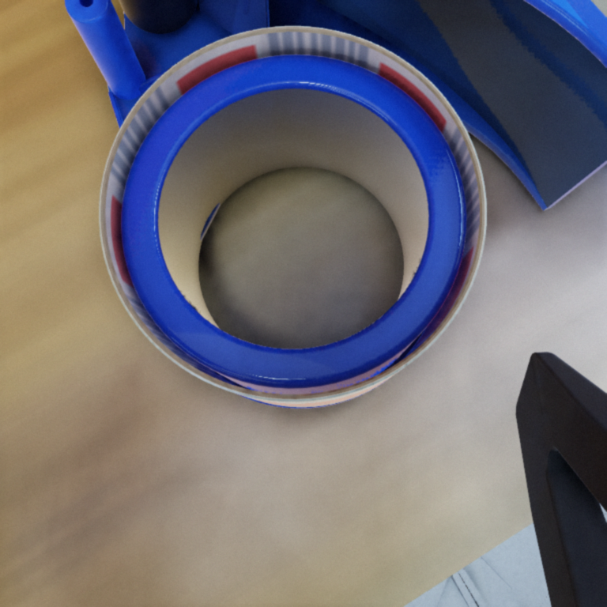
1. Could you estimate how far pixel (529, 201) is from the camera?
around 0.191 m
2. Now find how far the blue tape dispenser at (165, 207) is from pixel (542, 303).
around 0.106 m
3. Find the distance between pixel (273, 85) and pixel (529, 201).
around 0.086 m
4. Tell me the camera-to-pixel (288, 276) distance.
around 0.187 m
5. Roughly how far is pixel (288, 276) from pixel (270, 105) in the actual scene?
around 0.051 m
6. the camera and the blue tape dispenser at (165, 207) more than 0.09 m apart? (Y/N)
Y
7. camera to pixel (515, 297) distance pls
around 0.186 m
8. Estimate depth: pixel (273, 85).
around 0.146 m
